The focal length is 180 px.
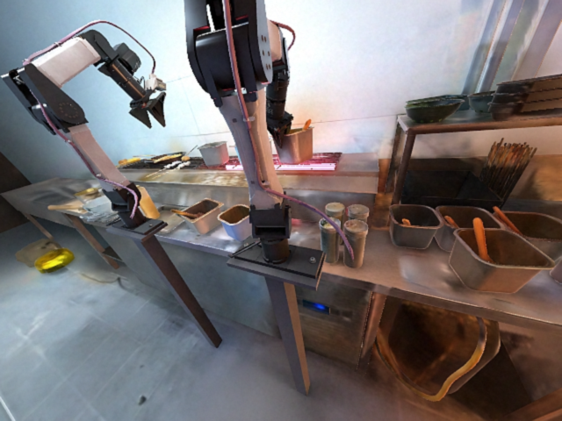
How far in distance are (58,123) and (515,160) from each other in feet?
4.43

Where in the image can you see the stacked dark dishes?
[534, 97]

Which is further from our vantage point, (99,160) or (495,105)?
(99,160)

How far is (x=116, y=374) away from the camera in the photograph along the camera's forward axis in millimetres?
1094

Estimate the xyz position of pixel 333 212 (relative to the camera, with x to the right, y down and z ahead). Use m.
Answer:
(0.171, 0.007, 0.594)

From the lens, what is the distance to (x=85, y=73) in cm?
130.4

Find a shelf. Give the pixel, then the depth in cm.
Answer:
(474, 122), 49.4 cm

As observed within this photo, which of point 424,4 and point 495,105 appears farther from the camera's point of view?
point 424,4

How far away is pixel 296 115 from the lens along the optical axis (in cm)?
91.8

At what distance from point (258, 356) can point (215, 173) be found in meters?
1.08

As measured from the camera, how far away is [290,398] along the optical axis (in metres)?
0.90

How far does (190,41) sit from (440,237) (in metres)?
0.78

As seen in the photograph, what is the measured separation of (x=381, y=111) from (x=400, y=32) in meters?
0.25

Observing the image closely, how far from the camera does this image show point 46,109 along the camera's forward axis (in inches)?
17.54

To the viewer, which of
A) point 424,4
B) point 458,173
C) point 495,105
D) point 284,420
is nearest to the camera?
point 495,105

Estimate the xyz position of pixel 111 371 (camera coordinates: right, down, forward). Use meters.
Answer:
(-1.041, 0.987, 1.113)

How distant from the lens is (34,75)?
16.27 inches

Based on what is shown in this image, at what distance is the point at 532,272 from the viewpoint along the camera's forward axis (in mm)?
392

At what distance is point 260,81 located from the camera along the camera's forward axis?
0.23m

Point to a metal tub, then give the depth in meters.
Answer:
(299, 140), 0.593 meters
